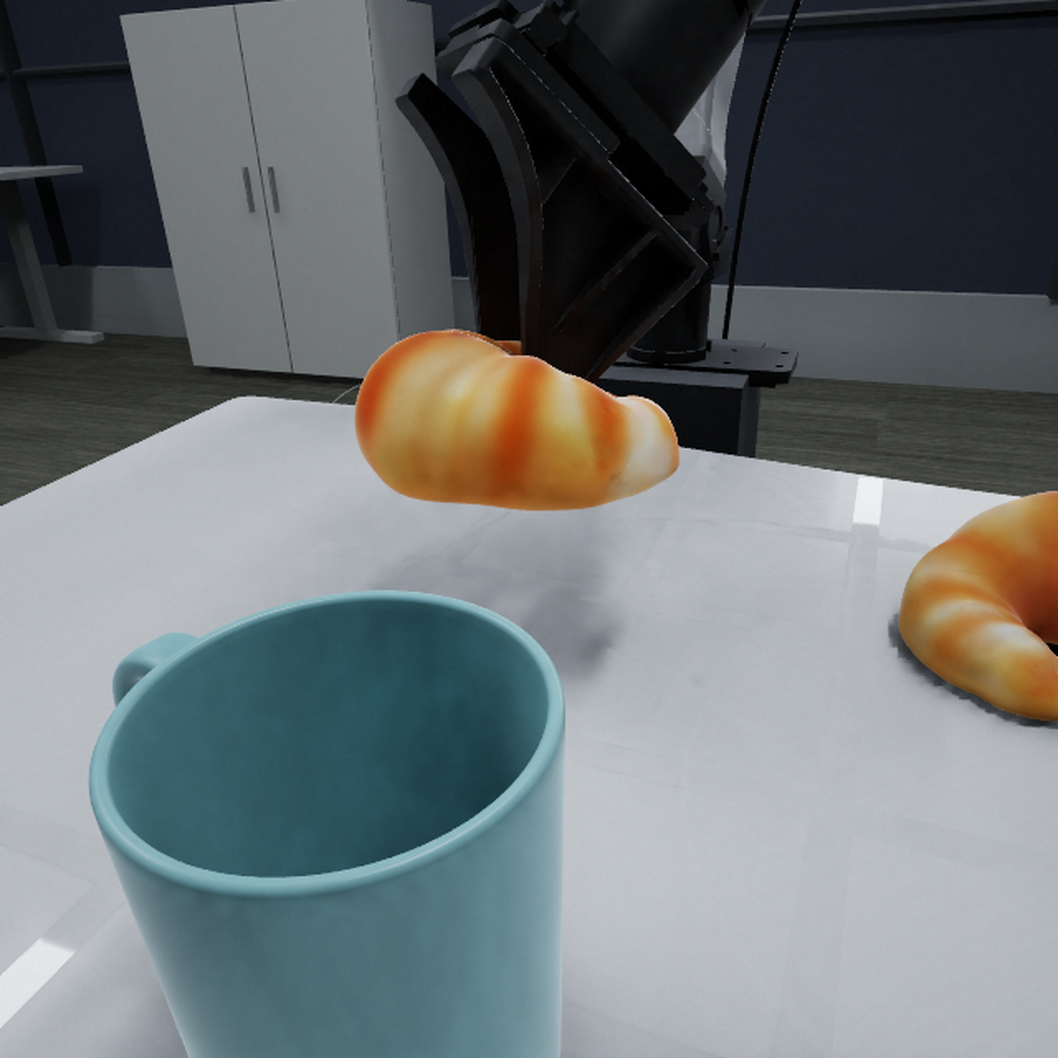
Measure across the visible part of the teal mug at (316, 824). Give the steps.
Physical size ≈ 6.8 cm
Edges: (97, 824), (563, 824)
Size in pixels = 563 − 97 = 466 px
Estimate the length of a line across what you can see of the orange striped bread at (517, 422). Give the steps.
Physical size ≈ 10.3 cm
Edges: (355, 407), (677, 438)
Size in pixels = √((677 − 355)² + (438 − 407)²) = 323 px
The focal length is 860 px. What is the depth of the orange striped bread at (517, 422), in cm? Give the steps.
Distance from the camera = focal length × physical size ÷ size in pixels = 860 × 10.3 ÷ 323 = 27.4 cm
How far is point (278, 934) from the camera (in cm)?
11.4
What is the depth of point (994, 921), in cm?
21.5
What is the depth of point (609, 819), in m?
0.250
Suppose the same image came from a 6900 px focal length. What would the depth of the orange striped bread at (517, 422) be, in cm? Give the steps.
Distance from the camera = focal length × physical size ÷ size in pixels = 6900 × 10.3 ÷ 323 = 220.0 cm
